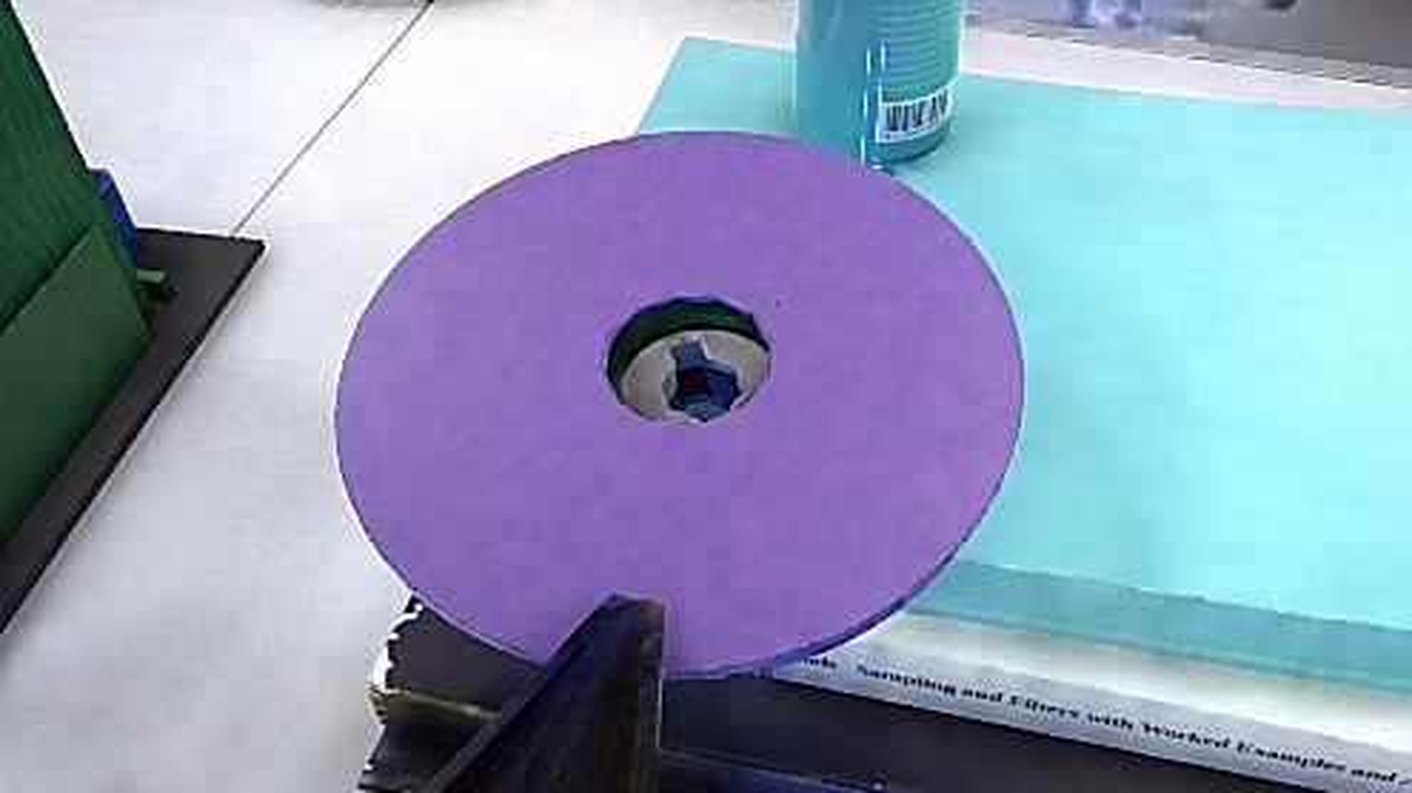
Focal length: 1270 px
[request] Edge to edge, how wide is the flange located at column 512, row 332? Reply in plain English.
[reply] That'd be about 0.127m.
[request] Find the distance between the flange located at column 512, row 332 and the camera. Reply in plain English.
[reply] 0.246m or so.
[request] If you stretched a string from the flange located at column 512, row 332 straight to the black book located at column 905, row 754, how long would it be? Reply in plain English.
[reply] It's about 0.127m.
